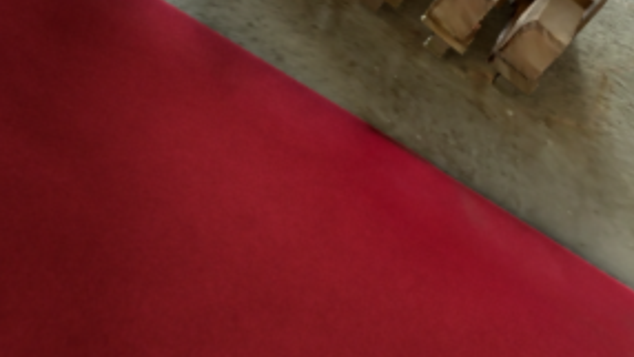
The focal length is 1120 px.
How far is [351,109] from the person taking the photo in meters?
1.323

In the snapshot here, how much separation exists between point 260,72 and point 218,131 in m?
0.113

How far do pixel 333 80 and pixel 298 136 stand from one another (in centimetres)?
11.4

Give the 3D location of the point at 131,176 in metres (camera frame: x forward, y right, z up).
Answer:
(1.126, -0.185, 0.002)

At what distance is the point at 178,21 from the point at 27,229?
339 millimetres

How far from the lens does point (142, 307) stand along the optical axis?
3.452 feet

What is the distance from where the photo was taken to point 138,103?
1179 millimetres

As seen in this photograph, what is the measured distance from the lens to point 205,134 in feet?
3.928

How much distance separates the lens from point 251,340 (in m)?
1.086

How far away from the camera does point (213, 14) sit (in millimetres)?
1306

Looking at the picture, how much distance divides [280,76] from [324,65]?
0.238 feet

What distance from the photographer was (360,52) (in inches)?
54.50

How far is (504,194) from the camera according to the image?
1.364 meters

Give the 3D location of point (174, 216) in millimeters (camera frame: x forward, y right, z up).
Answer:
(1123, -143, -38)

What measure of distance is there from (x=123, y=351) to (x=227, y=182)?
23.3 centimetres

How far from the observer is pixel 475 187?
4.421 feet

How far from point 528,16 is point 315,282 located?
0.491 meters

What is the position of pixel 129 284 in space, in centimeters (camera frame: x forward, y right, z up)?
(105.9, -17.6, -10.0)
